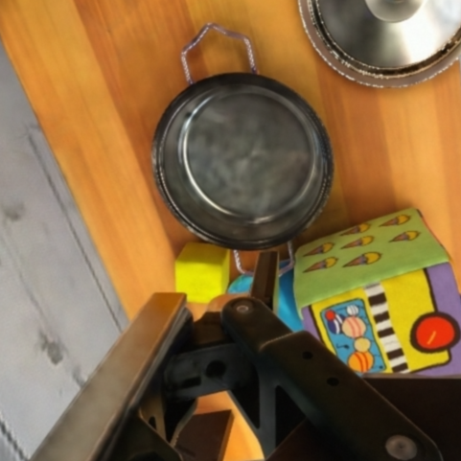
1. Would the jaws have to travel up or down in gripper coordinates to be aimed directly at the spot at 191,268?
down
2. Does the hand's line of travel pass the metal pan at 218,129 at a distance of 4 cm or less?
no
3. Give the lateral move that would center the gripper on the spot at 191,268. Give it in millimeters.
left 95 mm
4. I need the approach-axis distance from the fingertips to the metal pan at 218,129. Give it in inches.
4.4 in
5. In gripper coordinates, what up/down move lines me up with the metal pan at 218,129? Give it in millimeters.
up 34 mm
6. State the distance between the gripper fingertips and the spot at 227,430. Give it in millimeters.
236 mm
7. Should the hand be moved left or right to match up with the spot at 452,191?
right
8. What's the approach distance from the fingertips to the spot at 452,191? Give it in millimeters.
111 mm
